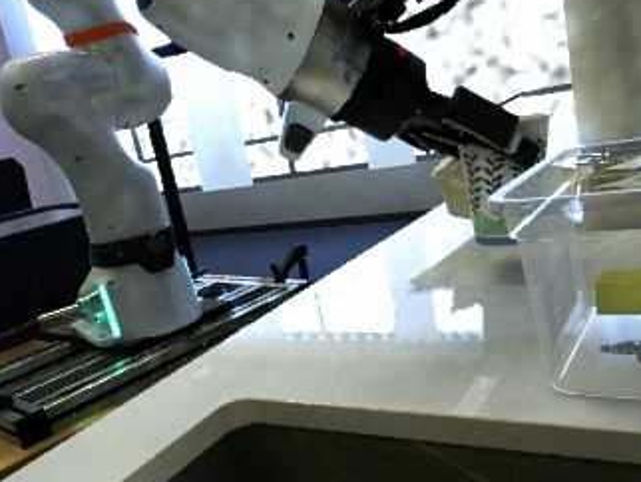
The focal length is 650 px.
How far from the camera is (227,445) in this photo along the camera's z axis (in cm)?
43.7

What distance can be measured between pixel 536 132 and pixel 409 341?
0.228 metres

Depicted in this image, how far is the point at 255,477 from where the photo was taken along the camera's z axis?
45.0cm

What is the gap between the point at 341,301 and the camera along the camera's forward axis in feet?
2.025

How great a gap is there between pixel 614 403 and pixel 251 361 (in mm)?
266

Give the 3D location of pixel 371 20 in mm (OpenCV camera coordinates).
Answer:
(39, -167, 527)

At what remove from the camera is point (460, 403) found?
1.216 feet

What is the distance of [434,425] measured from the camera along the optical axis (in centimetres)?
36.5

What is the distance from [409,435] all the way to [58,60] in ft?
2.178

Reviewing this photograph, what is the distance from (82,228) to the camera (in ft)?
4.070

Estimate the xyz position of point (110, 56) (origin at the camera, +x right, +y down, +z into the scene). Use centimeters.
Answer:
(-27.4, -23.5, 88.0)

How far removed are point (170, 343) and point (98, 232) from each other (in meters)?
0.182

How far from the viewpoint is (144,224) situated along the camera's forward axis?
0.897m

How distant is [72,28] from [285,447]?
0.691 metres

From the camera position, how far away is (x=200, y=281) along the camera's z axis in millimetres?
1245

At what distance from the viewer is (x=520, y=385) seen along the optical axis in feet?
1.246

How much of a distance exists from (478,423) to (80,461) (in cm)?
24.1

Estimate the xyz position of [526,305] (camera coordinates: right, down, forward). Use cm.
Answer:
(16.3, 5.3, 51.4)
